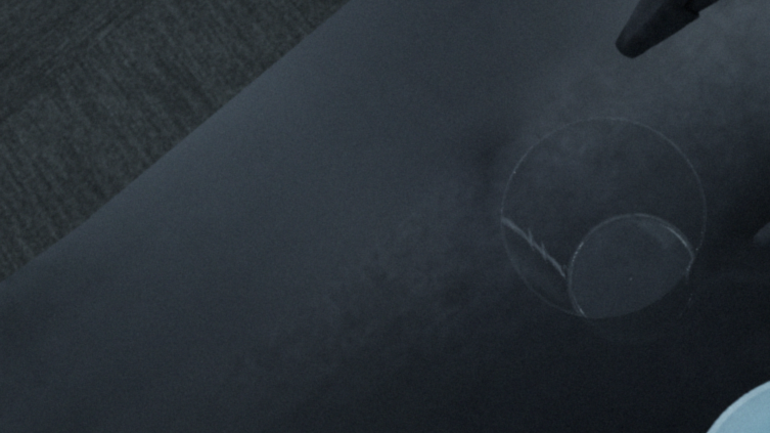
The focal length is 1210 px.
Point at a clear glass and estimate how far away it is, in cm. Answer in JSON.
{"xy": [603, 220], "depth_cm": 52.8}
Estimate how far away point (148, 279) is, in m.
0.571
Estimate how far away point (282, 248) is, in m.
0.562
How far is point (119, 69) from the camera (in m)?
1.506
